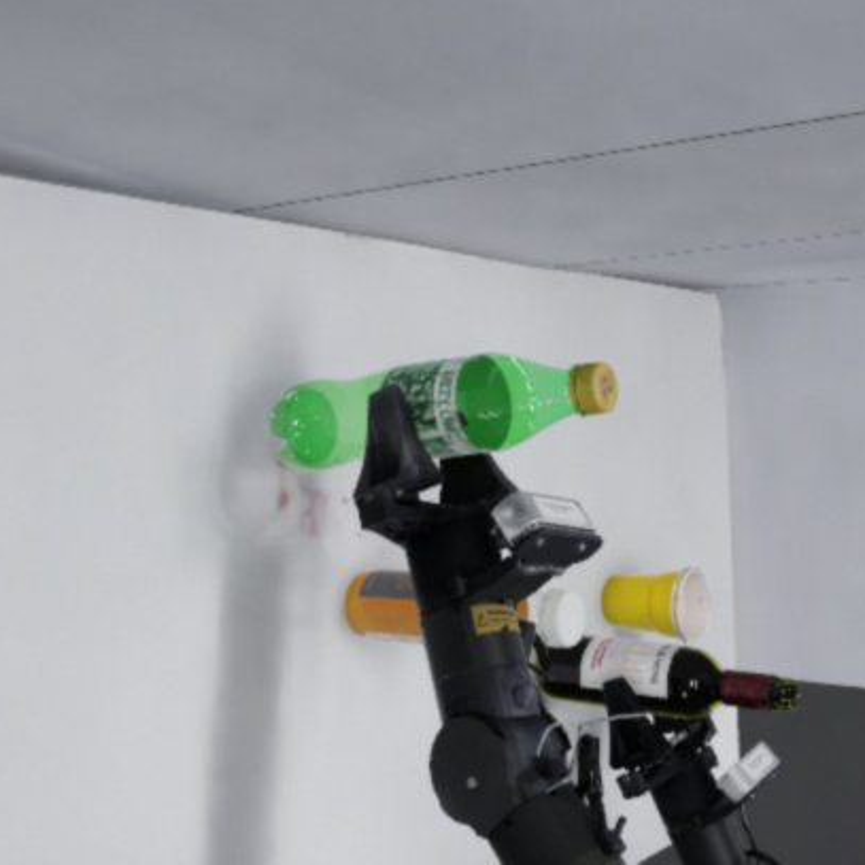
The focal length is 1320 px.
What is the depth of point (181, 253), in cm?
88.3
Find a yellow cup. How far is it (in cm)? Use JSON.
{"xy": [653, 594], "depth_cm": 126.4}
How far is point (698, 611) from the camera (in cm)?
130.1
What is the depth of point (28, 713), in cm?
76.8
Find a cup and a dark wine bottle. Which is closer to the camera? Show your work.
Cup: pixel (698, 608), depth ~ 130.2 cm
Dark wine bottle: pixel (664, 693), depth ~ 111.7 cm
Depths: 111.7 < 130.2
Closer: dark wine bottle
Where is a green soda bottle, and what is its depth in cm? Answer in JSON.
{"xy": [526, 394], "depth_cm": 77.4}
